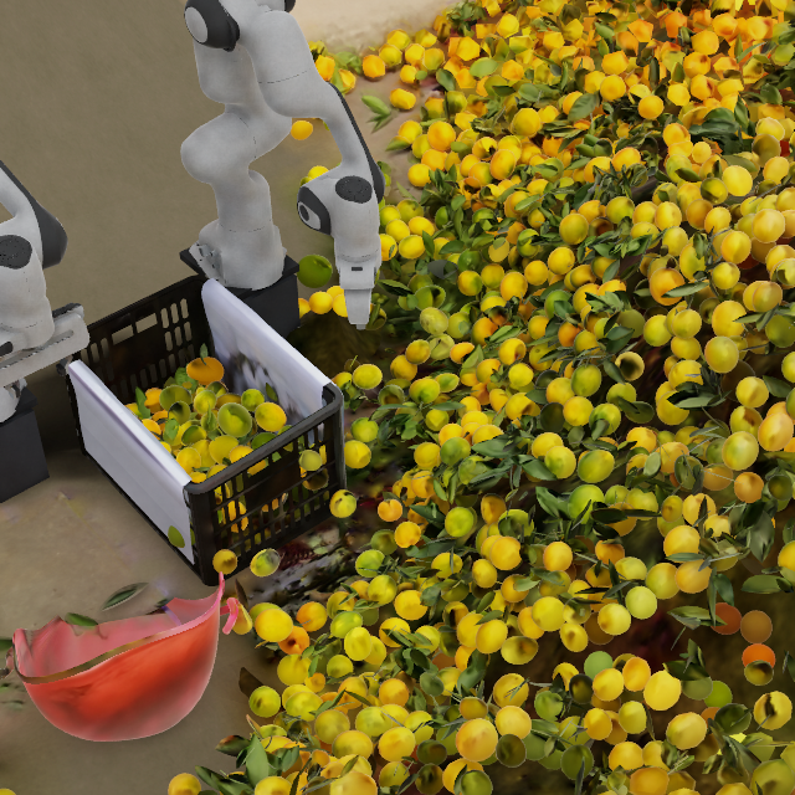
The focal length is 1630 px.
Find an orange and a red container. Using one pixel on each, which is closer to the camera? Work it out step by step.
Orange: pixel (213, 369), depth ~ 334.1 cm
Red container: pixel (128, 670), depth ~ 265.6 cm
Depths: 265.6 < 334.1
Answer: red container
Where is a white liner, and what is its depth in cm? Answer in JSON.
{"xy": [159, 475], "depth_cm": 296.0}
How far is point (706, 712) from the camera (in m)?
2.578
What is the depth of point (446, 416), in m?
3.225
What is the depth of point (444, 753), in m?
2.585
